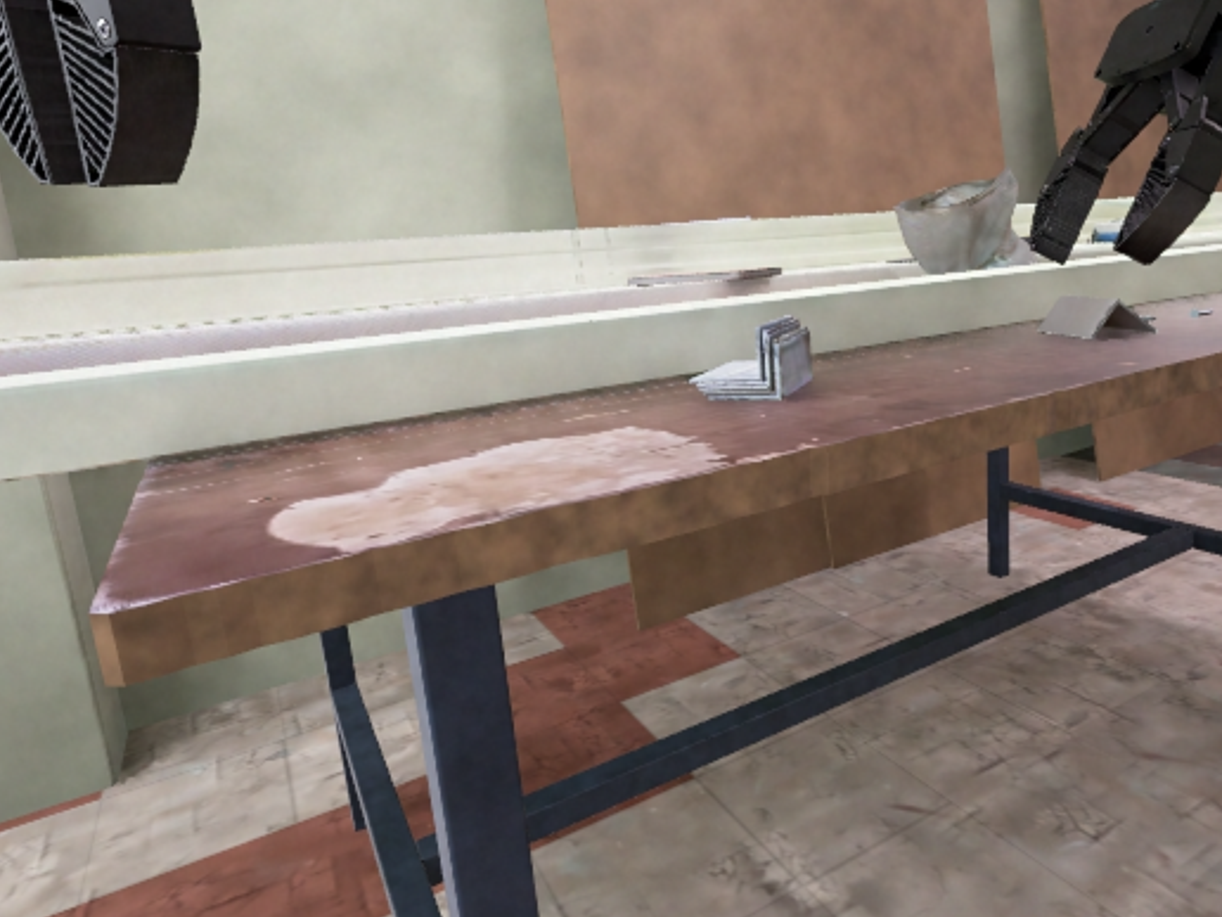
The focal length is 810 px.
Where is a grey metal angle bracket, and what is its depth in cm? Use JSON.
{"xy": [1064, 323], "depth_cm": 51.8}
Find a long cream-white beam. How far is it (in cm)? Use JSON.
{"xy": [394, 387], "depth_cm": 38.6}
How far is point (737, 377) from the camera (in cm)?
38.3
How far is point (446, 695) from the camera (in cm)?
38.7
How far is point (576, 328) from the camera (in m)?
0.426
